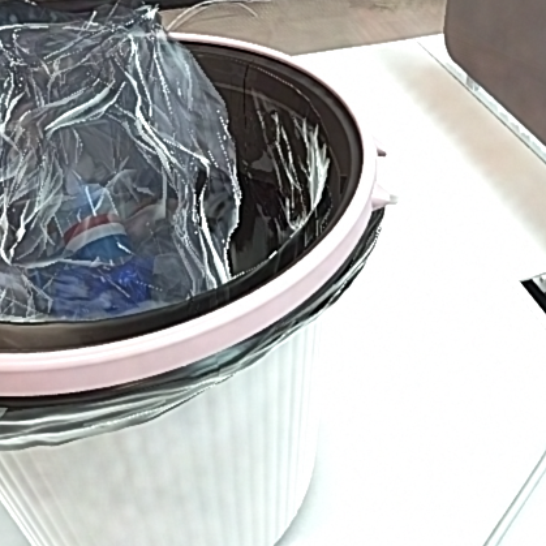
Let me know whether the point at [497, 154] is farther from the camera than 0.31m. Yep.
which of the point at [469, 171] and the point at [437, 52] does the camera see from farther away The point at [437, 52].
depth from camera for the point at [369, 132]
Measure in m. About 0.322m.
How far is the point at [369, 132] away from the point at [497, 154] in m? About 0.480m.
What's the camera depth reading for the point at [275, 528] in m? About 0.439m.
